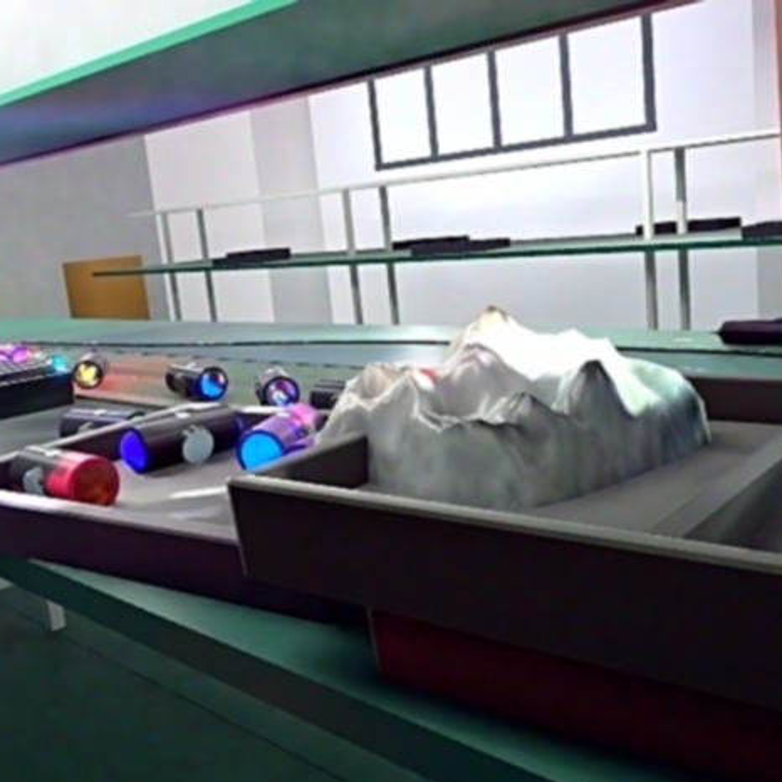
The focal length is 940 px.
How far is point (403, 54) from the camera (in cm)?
113.3
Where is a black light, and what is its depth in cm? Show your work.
Position in the image: (150, 440)
Edges: (121, 453), (241, 426)
Size in the image = sqrt((241 - 121)^2 + (453 - 426)^2) = 123 px
Physical size: about 11.1 cm
Distance from the camera = focal length * physical size / size in the image = 940 * 11.1 / 123 = 84.8 cm
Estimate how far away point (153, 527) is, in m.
0.57
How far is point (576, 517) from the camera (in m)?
0.43
